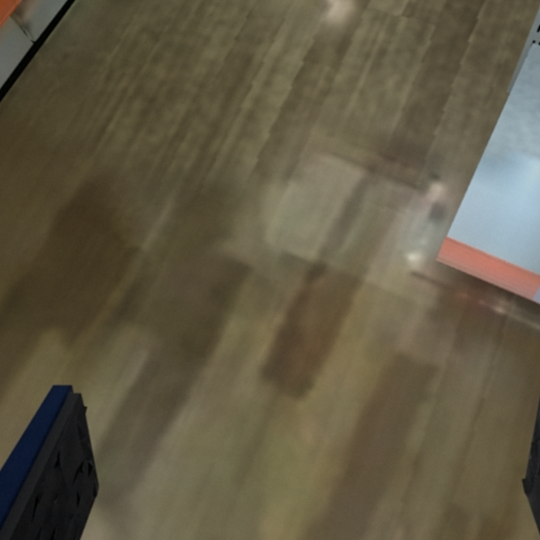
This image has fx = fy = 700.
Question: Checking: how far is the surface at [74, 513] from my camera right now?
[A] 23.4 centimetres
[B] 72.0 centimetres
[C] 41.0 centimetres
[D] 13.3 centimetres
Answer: D

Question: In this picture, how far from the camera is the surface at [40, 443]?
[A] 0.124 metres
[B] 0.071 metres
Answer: A

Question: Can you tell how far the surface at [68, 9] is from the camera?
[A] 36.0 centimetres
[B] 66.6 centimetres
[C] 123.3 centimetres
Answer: C

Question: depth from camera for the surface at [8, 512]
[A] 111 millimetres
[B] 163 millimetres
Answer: A

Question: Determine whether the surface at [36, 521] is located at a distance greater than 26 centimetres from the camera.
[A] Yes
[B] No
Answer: B

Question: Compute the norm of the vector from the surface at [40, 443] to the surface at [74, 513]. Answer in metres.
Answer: 0.018 metres.

